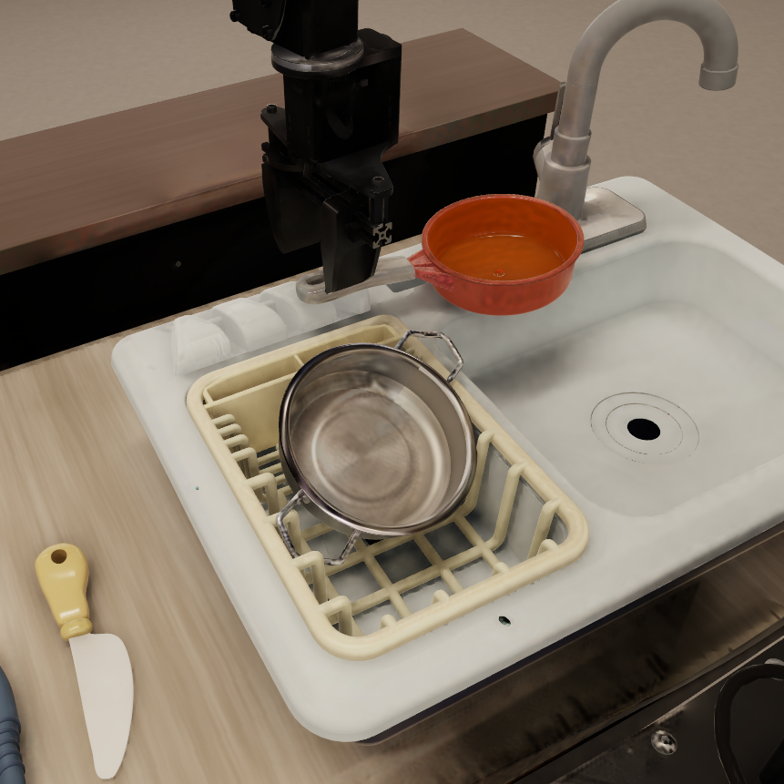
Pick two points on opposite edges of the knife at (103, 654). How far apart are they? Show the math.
True size ~ 2.6 cm
Edge pixels: (74, 664), (126, 648)
Size in pixels = sqrt((126 - 74)**2 + (664 - 648)**2) = 54 px
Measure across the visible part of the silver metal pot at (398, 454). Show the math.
True size ~ 10.0 cm
Edge pixels: (353, 343), (385, 539)
Size in pixels = sqrt((385 - 353)**2 + (539 - 343)**2) = 199 px
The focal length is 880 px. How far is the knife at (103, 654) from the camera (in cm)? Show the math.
Depth = focal length * true size / size in pixels = 880 * 2.6 / 54 = 42.4 cm
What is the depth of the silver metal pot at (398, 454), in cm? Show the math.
Depth = focal length * true size / size in pixels = 880 * 10.0 / 199 = 44.2 cm
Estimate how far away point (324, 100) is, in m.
0.379
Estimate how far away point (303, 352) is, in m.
0.479
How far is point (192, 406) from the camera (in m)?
0.449
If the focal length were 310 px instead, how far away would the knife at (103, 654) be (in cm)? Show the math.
Depth = focal length * true size / size in pixels = 310 * 2.6 / 54 = 14.9 cm
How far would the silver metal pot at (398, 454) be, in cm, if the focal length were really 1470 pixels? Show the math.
Depth = focal length * true size / size in pixels = 1470 * 10.0 / 199 = 73.9 cm
